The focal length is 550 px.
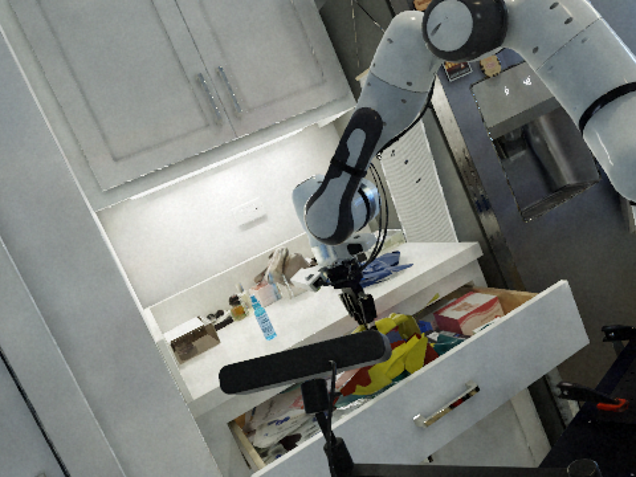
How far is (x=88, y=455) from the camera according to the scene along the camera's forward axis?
104.8 centimetres

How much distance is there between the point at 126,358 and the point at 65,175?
14.64 inches

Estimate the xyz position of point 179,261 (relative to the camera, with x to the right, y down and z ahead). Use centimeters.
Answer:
(-46.2, 7.8, 183.7)

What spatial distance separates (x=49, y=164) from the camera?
41.13 inches

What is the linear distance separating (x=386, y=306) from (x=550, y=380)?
53.7cm

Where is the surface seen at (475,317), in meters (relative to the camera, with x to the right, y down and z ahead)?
(0.393, 0.197, 1.355)

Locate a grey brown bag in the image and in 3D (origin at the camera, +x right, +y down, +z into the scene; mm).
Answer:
(290, 266), at (-85, 90, 1722)

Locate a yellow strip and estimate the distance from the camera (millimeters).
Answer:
[411,358], 1146 millimeters

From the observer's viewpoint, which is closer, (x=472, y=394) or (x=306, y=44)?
(x=472, y=394)

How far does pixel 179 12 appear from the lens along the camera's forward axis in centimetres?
152.8

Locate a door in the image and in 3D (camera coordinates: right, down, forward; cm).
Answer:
(282, 47), at (-10.5, -57.2, 163.6)

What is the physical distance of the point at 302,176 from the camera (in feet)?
6.52

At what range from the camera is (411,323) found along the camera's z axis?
1238 mm

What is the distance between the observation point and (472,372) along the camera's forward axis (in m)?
1.10

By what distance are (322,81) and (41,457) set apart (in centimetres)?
122.0

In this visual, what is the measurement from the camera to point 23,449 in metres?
1.02

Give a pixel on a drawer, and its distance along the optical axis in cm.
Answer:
[465, 383], 109.5 cm

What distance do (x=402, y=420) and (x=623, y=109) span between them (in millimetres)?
666

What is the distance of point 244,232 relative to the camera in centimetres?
191.3

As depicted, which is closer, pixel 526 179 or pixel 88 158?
pixel 88 158

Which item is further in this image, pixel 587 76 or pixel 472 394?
pixel 472 394
